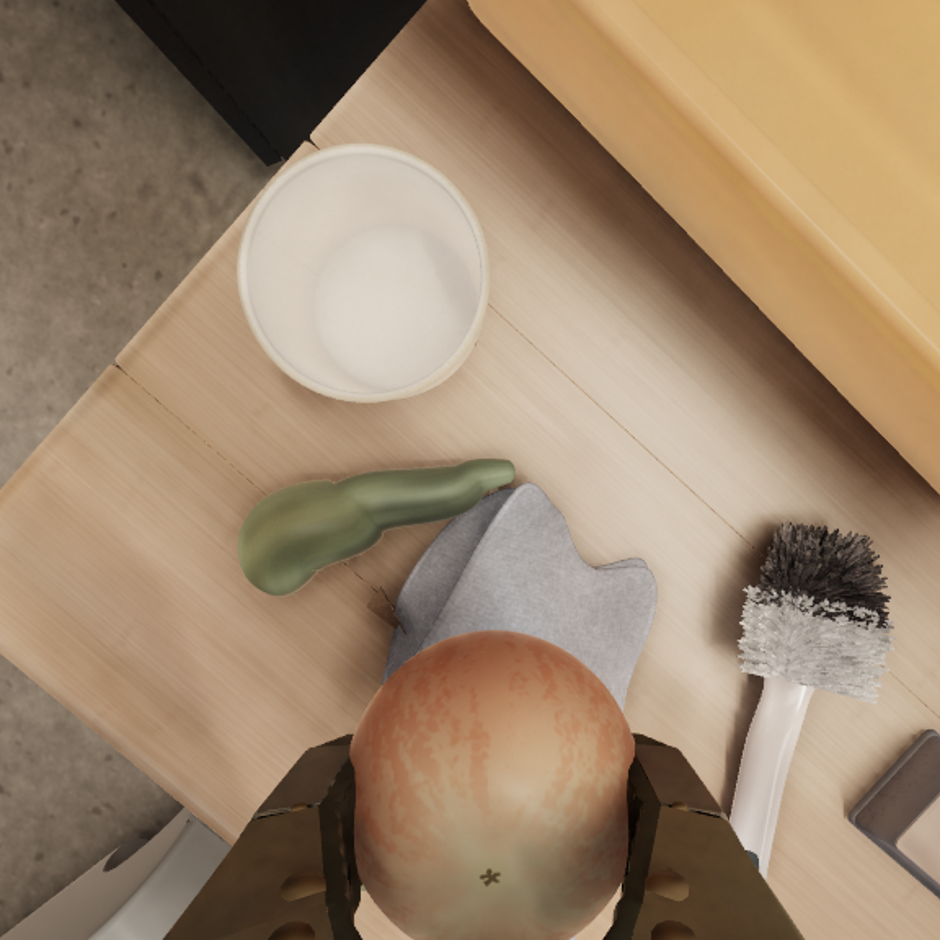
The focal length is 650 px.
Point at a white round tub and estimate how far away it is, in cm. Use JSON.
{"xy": [407, 245], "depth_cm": 31.8}
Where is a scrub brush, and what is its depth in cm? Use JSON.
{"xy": [805, 591], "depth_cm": 29.7}
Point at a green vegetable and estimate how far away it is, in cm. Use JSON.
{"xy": [314, 526], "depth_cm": 28.9}
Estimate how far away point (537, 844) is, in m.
0.131
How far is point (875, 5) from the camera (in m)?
0.311
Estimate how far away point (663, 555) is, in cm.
33.3
